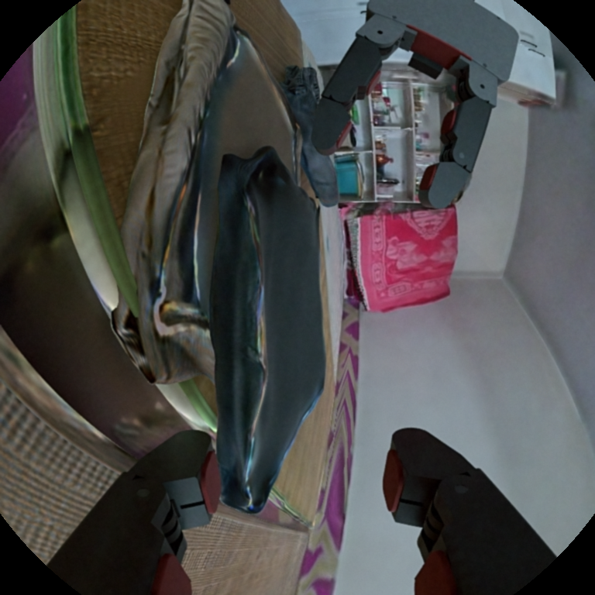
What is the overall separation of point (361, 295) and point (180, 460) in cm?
201.2

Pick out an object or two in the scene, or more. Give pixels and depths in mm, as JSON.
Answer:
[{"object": "dark folded garment", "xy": [280, 314], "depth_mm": 225}]

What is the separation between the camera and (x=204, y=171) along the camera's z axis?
140mm

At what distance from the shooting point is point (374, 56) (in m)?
0.162

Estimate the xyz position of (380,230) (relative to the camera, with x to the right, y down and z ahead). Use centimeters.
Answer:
(60.8, -48.9, 173.8)

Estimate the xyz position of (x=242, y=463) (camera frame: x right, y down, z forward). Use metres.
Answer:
(-0.039, 0.119, 0.151)

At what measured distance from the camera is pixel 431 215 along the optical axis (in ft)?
5.398

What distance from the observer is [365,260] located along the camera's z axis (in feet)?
6.179

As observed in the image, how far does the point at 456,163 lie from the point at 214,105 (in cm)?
22.4

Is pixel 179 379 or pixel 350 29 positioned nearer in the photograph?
pixel 179 379

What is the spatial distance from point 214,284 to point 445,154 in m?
0.261

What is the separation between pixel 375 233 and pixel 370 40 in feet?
5.536

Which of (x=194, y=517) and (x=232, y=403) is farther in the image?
(x=232, y=403)

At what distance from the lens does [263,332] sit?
153 millimetres

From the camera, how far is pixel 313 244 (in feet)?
1.054

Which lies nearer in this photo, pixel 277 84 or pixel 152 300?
pixel 152 300

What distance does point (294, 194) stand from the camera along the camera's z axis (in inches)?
8.75

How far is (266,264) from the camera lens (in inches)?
7.09
